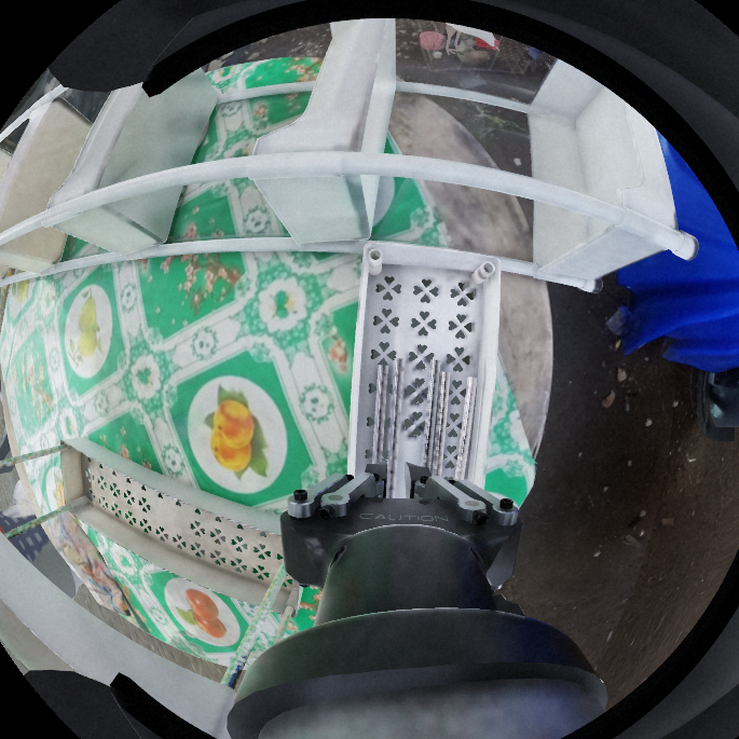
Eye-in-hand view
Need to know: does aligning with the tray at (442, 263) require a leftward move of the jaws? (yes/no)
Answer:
no
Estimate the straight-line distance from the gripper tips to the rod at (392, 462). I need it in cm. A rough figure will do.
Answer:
roughly 2 cm
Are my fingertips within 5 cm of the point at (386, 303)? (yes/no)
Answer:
no
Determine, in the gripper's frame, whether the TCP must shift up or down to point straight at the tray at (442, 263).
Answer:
up
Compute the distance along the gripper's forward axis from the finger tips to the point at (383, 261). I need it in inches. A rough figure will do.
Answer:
roughly 1 in
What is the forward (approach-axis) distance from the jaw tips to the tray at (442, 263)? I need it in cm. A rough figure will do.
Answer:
roughly 2 cm
